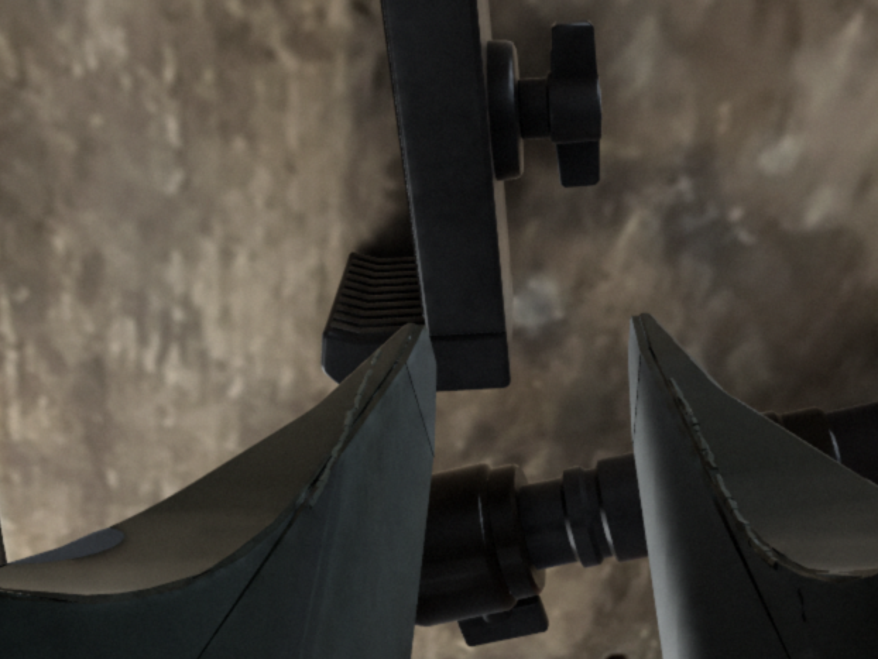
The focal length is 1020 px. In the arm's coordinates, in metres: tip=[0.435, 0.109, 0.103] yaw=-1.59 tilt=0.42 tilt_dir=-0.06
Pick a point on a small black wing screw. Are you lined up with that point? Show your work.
Small black wing screw: pixel (568, 99)
Going straight down, the gripper lands at: (526, 160)
Offset right in the image ~ 0.008 m
Offset up in the image ~ 0.018 m
Image right, in the arm's axes = (cos(yaw), sin(yaw)) = (cos(-1.59), sin(-1.59)) = (-0.019, -1.000)
Image up, in the arm's axes = (-sin(yaw), cos(yaw)) = (1.000, -0.019)
Move = offset right * image right + offset up * image up = 0.008 * (-0.019, -1.000) + 0.018 * (1.000, -0.019) = (0.018, -0.008) m
Target = tip + move = (0.435, 0.109) + (0.018, -0.008) = (0.453, 0.101) m
Length of the move = sqrt(0.018**2 + (-0.008)**2) = 0.01970 m
Lined up (within 0.02 m)? 0.01970 < 0.02, so yes
